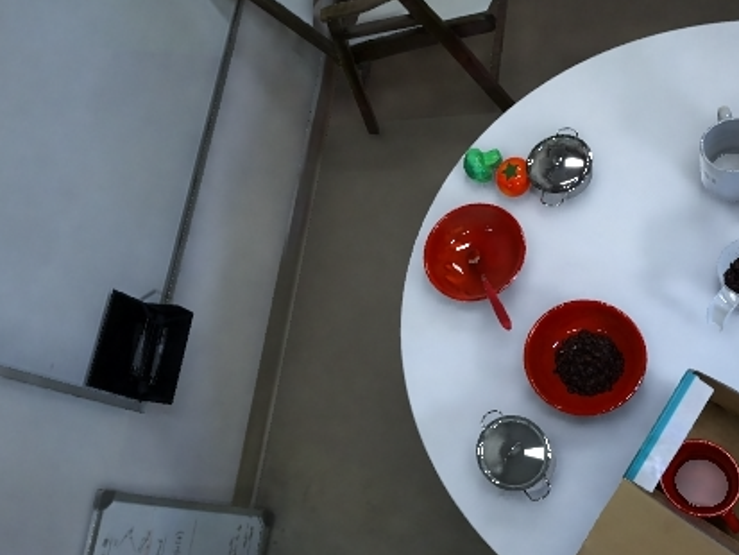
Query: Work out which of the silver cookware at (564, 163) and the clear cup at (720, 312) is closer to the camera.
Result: clear cup
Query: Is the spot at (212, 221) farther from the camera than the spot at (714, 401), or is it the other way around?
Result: spot at (212, 221)
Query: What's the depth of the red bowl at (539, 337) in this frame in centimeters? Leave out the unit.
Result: 112
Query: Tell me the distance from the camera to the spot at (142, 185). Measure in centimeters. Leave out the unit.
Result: 162
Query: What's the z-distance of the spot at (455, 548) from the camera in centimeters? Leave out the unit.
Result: 183
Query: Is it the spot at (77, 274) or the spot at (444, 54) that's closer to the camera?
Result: spot at (77, 274)
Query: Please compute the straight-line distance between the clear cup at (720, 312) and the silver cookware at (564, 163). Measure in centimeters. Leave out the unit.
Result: 31
